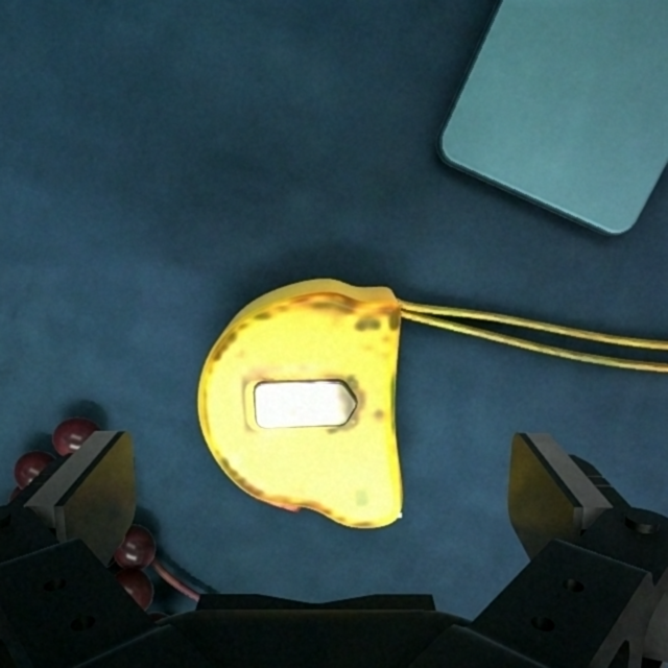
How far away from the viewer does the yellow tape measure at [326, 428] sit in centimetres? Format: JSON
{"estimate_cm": 20.2}
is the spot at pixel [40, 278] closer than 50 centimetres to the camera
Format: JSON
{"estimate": true}
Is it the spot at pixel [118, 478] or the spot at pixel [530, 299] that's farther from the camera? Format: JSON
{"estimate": "spot at pixel [530, 299]"}
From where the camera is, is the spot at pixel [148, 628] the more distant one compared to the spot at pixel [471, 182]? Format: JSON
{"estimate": false}
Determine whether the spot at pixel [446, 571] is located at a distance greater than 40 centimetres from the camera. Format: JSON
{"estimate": false}
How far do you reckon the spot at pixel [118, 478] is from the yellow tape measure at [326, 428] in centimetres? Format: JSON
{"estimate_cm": 7.9}
